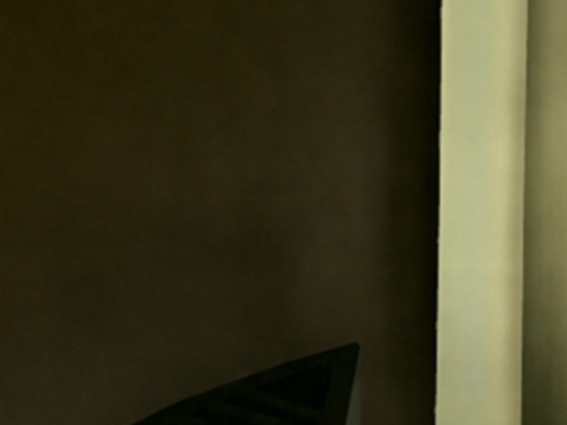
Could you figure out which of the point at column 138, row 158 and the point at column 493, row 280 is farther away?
The point at column 138, row 158 is farther.
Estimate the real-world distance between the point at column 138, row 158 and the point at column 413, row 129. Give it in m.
Straight line: 0.024 m.
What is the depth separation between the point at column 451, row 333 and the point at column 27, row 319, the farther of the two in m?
The point at column 27, row 319 is farther by 0.038 m.
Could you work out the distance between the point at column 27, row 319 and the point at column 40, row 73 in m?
About 0.023 m.
